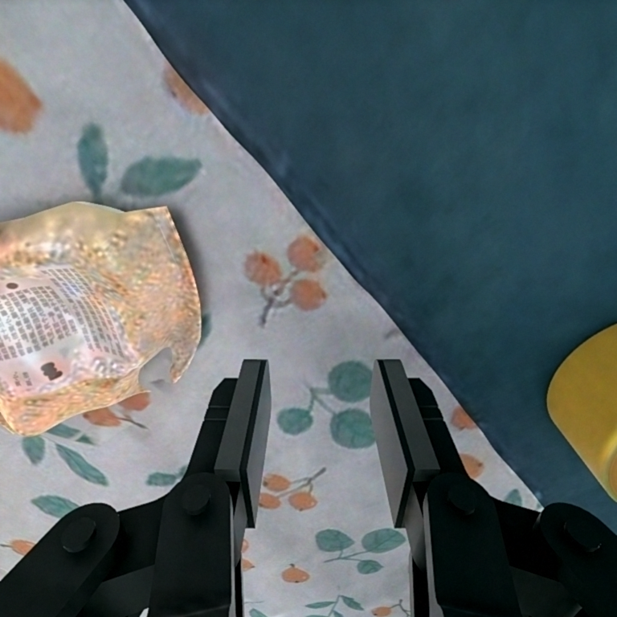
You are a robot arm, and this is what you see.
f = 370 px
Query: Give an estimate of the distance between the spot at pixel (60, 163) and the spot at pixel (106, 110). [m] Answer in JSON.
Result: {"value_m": 0.034}
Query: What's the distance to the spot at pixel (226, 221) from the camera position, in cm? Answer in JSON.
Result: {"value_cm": 17.8}
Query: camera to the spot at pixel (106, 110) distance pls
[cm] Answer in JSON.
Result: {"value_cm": 15.5}
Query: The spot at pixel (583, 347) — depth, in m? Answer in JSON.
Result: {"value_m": 0.205}
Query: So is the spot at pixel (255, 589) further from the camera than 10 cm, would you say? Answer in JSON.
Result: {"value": true}
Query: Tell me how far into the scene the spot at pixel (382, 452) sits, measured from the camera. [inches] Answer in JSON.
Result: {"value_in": 3.9}
